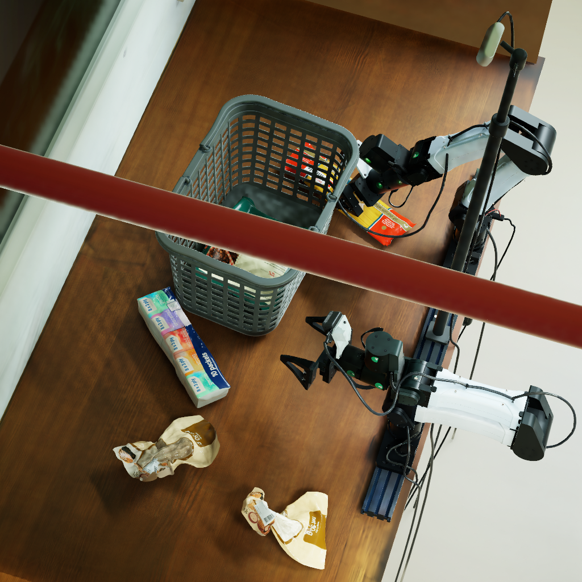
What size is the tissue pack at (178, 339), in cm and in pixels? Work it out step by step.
True span: about 26.0 cm
Opposite edges: (150, 293), (215, 400)
Span in the image = sqrt((215 - 150)^2 + (400 - 293)^2) = 125 px
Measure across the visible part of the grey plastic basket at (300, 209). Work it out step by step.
True span: about 30.4 cm
Opposite edges: (203, 138), (343, 190)
Span in the image = sqrt((343 - 203)^2 + (190 - 138)^2) = 149 px
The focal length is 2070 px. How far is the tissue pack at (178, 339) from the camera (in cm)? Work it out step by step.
Depth = focal length * true span / span in the image = 2070 * 26.0 / 125 = 430.6 cm
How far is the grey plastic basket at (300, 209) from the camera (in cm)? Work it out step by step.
Depth = focal length * true span / span in the image = 2070 * 30.4 / 149 = 422.3 cm
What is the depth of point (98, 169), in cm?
431.2
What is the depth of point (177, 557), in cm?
396.2
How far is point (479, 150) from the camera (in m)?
4.137
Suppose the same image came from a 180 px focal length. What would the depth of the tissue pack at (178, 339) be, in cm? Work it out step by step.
Depth = focal length * true span / span in the image = 180 * 26.0 / 125 = 37.4 cm
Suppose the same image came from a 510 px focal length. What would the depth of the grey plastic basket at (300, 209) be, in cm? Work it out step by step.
Depth = focal length * true span / span in the image = 510 * 30.4 / 149 = 104.1 cm
